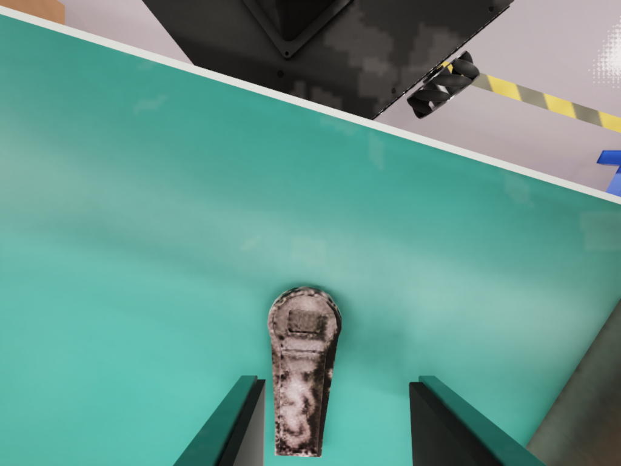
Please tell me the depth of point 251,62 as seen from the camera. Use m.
0.468 m

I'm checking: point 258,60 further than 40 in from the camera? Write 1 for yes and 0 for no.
0

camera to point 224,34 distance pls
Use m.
0.458 m

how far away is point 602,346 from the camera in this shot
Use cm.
6.7 cm

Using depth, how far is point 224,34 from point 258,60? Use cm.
7.6 cm

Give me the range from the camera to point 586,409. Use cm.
6.7 cm

